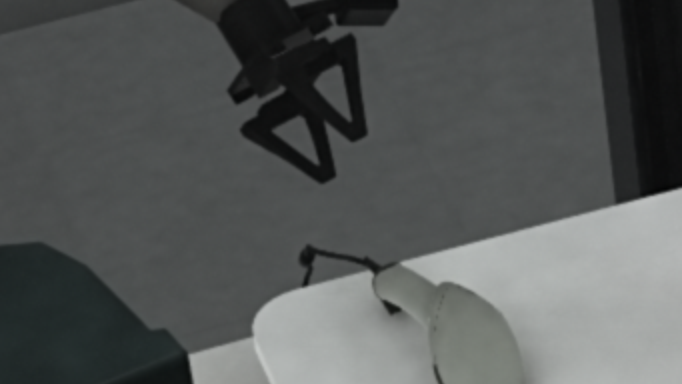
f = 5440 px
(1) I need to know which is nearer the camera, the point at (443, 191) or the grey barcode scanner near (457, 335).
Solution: the grey barcode scanner near (457, 335)
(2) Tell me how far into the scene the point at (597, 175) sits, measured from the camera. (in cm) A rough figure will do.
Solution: approx. 581 cm
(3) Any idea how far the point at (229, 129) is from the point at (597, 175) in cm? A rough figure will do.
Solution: approx. 43 cm
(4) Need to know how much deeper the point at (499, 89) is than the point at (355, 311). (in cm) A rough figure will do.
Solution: approx. 155 cm
